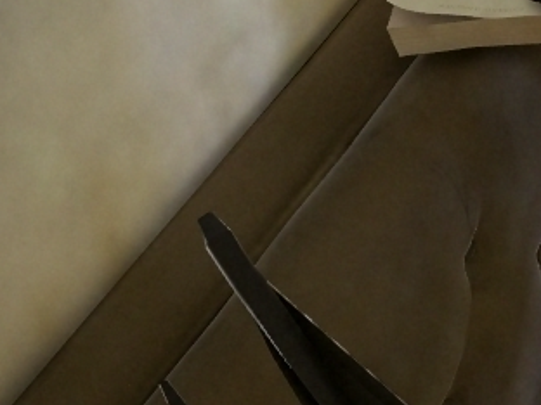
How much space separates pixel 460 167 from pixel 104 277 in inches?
9.52

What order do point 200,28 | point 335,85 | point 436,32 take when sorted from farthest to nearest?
point 335,85 > point 436,32 > point 200,28

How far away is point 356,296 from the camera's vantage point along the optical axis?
570 millimetres

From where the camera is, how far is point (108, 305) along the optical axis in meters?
0.614

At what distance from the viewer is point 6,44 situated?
0.433 metres

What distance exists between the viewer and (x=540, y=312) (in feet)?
2.455

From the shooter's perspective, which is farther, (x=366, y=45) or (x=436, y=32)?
(x=366, y=45)

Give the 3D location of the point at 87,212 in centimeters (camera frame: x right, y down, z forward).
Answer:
(-10.7, 0.5, 55.5)

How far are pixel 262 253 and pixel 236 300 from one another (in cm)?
5.2

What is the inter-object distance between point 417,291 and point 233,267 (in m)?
0.231

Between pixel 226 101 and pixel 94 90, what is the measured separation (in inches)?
5.56

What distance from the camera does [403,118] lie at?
24.48 inches

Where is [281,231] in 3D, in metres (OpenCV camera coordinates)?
(0.007, 0.018, 0.613)

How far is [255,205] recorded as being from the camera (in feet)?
2.103

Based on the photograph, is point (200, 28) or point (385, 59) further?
point (385, 59)

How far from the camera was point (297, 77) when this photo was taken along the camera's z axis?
0.695m

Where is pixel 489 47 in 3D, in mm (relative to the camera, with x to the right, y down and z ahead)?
(151, -107, 643)

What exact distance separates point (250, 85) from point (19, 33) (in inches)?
9.25

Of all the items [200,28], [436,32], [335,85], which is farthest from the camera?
[335,85]

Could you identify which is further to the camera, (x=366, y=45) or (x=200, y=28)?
(x=366, y=45)

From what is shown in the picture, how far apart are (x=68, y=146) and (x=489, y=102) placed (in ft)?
0.944

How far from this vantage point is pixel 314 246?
578 millimetres

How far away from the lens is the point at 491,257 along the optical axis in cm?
69.0
